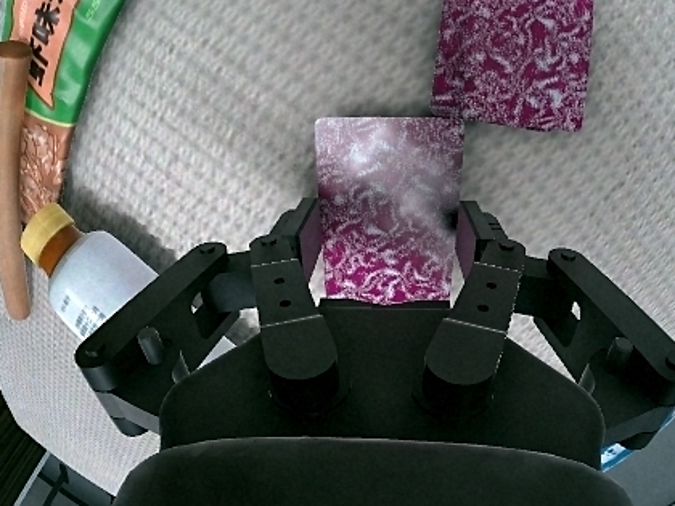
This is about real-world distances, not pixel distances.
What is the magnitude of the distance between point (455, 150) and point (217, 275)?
3.69 inches

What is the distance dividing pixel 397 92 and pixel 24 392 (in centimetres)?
54.4

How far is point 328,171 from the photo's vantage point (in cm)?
14.2

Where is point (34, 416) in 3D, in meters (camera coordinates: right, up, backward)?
(-0.437, -0.239, -0.390)

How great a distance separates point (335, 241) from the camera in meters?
0.157

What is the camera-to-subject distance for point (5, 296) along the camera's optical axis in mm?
229

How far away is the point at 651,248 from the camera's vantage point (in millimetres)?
159

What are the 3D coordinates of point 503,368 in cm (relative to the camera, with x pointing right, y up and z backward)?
(3.1, -2.3, -6.5)

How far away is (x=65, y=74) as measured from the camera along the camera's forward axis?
0.143 m

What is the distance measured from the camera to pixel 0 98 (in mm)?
130

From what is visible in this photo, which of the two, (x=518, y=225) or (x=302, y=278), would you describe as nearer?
(x=302, y=278)

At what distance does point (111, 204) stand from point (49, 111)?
2.61 inches

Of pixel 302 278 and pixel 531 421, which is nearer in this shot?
pixel 531 421

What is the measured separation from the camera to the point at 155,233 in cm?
20.1

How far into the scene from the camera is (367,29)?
136 mm

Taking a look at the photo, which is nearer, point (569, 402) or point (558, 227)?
point (569, 402)

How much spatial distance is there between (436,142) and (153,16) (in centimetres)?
14.6
